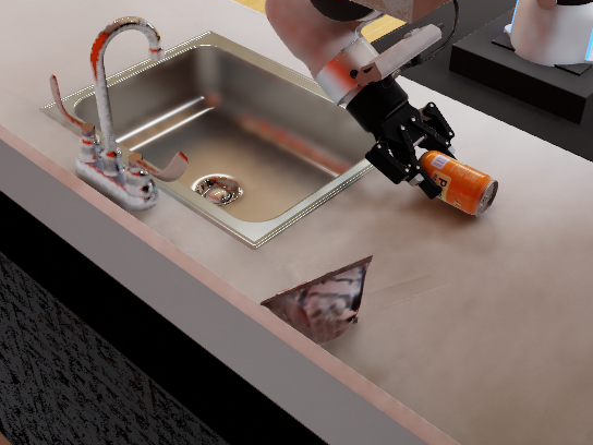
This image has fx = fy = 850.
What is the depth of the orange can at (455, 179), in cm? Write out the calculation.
True size ≈ 5.5 cm
Opposite edges: (445, 201), (464, 163)
Apparent size = √((464 - 445)² + (201 - 163)²) = 42 px
Depth = focal length × true size / apparent size = 850 × 5.5 / 42 = 111.3 cm
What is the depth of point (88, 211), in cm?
98.9
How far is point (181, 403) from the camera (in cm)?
107.1
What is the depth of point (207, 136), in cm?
146.6
